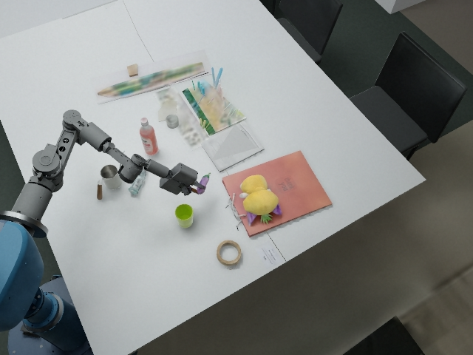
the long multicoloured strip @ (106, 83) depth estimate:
2.16 metres
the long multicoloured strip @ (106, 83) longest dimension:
0.60 metres
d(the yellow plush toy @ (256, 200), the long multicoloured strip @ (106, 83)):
1.02 metres
